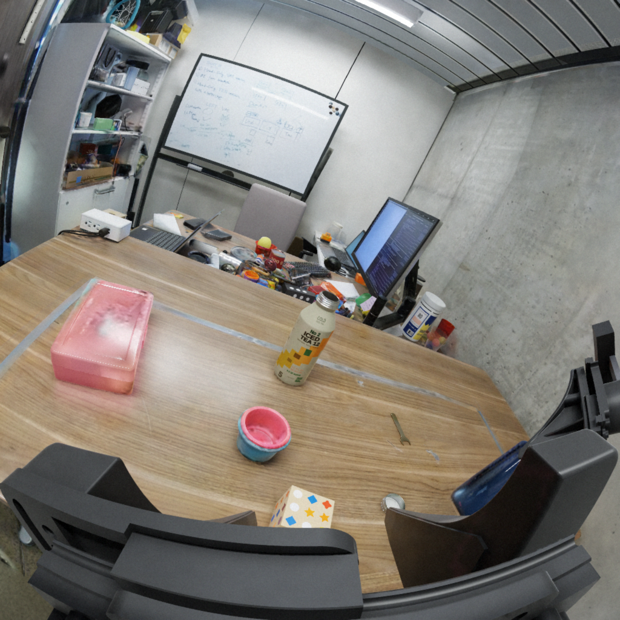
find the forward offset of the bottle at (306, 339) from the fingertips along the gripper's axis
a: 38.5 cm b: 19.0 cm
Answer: a
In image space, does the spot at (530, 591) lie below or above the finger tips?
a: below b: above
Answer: a
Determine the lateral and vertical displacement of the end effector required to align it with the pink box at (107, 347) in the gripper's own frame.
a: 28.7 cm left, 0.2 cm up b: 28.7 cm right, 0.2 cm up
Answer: a
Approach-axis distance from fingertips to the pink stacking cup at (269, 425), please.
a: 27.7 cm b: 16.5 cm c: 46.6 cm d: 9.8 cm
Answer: a
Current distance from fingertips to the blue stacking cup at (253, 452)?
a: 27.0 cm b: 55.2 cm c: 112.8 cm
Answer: a
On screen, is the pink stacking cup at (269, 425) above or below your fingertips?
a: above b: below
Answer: a
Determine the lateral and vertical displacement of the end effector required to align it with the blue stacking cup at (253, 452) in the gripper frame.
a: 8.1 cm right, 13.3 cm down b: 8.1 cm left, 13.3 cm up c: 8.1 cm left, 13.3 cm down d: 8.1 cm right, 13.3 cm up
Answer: c
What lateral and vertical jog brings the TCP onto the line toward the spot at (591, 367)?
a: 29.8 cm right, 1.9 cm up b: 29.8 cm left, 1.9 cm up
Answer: a
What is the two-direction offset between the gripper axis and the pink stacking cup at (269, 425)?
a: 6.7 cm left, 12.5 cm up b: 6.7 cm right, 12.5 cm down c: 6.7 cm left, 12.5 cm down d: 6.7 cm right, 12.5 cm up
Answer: c
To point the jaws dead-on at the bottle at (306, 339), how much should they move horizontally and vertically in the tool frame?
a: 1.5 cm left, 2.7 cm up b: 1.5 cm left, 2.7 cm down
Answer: b
